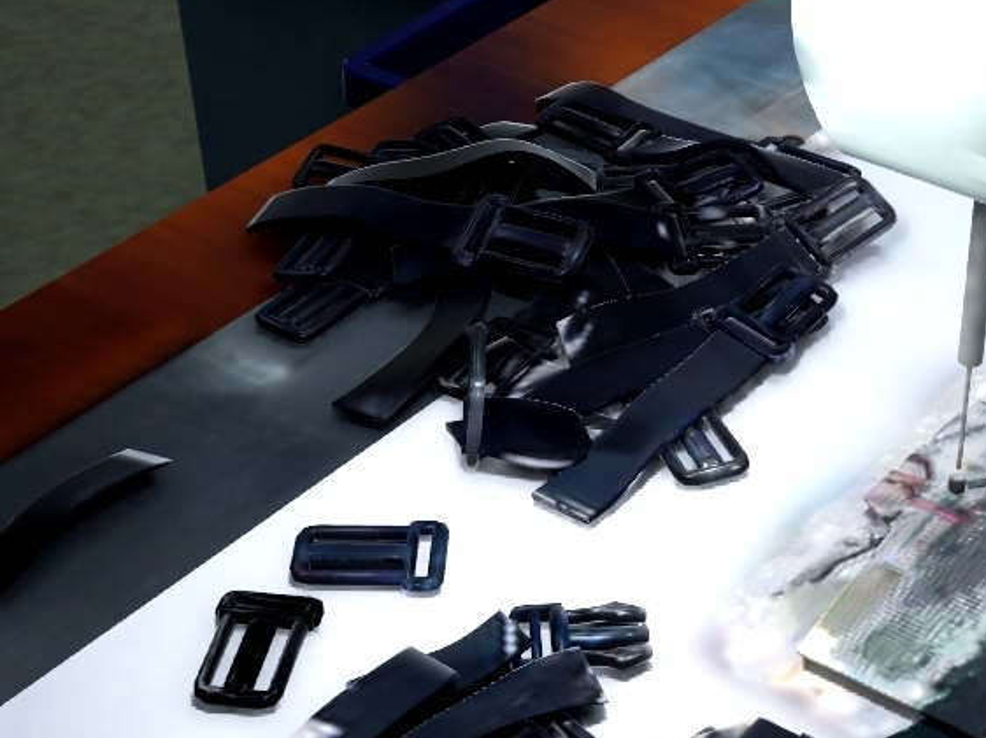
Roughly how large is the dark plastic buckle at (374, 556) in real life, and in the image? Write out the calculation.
Actual size ≈ 4.4 cm
Edge pixels: (291, 556), (447, 556)
Size in the image = 447 - 291 = 156 px
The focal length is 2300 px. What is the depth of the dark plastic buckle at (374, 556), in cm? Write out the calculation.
Distance = focal length · actual size / size in the image = 2300 · 4.4 / 156 = 64.9 cm
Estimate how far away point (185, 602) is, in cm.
64.2
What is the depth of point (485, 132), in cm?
83.4
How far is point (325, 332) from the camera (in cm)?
75.4
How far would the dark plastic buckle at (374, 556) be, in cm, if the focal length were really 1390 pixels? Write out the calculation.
Distance = focal length · actual size / size in the image = 1390 · 4.4 / 156 = 39.2 cm
